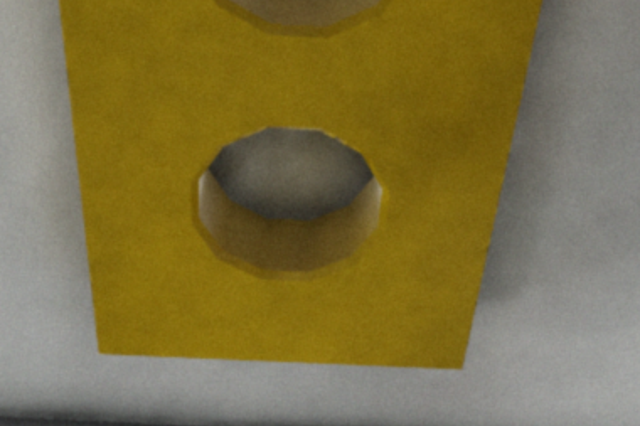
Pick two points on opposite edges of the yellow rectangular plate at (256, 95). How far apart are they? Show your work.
Real span: about 5.8 cm
Edges: (69, 95), (521, 95)
Span in pixels = 521 - 69 = 452 px
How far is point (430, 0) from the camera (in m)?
0.112
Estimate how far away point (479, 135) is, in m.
0.123
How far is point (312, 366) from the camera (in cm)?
17.1
